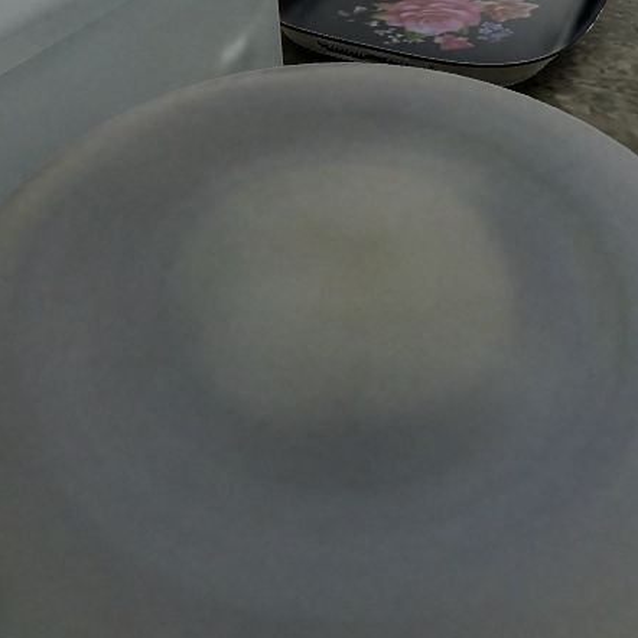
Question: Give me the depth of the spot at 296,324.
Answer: Approx. 3.9cm.

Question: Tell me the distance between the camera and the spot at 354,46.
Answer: Approx. 27.0cm.

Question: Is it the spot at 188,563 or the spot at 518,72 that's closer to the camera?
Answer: The spot at 188,563.

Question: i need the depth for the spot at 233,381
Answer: Approx. 3.7cm.

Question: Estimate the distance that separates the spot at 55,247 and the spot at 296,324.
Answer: Approx. 2.3cm.

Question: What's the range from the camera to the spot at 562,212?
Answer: Approx. 4.7cm.

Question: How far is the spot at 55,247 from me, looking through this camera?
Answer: Approx. 4.4cm.

